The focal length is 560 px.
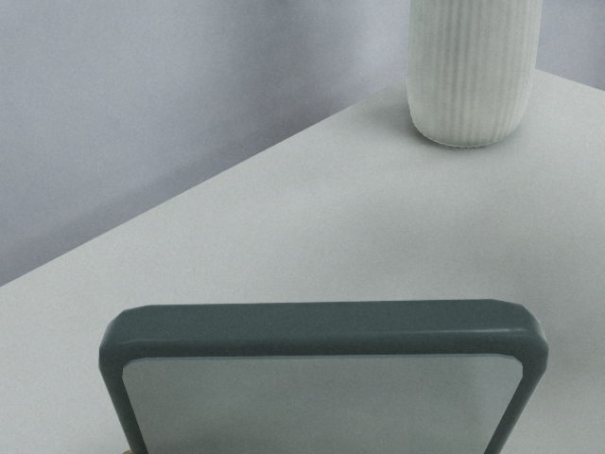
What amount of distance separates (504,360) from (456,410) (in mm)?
17

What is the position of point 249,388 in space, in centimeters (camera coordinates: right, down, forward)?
(-1.0, 3.0, 10.3)

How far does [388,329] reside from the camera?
0.308 ft

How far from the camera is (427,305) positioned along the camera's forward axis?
0.097 metres

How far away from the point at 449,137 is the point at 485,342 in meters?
0.359

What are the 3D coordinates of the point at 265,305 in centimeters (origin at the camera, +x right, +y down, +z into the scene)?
(-0.7, 1.4, 9.9)

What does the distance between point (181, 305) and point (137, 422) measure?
0.098 feet

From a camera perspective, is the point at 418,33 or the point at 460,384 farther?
the point at 418,33

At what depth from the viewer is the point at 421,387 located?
0.101 meters

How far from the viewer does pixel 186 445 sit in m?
0.118

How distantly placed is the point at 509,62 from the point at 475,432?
1.093 feet

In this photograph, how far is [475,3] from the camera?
0.359 metres

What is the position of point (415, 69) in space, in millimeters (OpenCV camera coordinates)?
(85, -118, 418)

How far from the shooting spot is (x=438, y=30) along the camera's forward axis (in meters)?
0.382

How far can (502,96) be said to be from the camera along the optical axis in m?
0.401

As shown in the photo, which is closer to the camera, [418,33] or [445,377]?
[445,377]

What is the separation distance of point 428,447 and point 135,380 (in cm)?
6.1

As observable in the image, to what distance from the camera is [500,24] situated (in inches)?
14.43

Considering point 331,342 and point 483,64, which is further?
point 483,64

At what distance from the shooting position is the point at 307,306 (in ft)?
0.323
